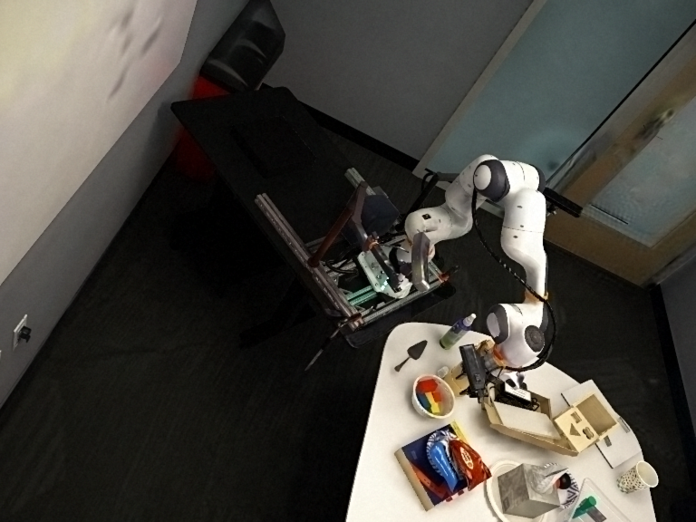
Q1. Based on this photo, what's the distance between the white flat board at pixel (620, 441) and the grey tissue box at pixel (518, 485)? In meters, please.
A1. 0.65

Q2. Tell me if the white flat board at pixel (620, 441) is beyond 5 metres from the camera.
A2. No.

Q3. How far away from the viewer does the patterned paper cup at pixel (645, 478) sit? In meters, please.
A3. 2.17

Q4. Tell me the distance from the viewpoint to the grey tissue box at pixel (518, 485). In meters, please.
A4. 1.90

